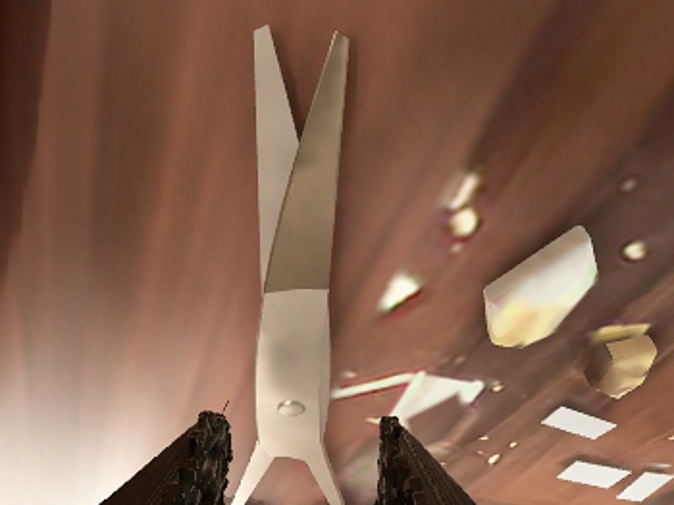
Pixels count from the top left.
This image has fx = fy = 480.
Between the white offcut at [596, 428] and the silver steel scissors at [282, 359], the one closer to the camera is the silver steel scissors.
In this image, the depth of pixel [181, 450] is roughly 0.076 metres.
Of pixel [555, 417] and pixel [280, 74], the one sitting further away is pixel [555, 417].
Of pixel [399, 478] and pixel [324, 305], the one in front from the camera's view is pixel [399, 478].
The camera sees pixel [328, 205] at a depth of 0.084 metres.
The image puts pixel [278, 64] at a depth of 0.068 metres.
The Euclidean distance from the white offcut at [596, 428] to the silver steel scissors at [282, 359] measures 0.091 metres.
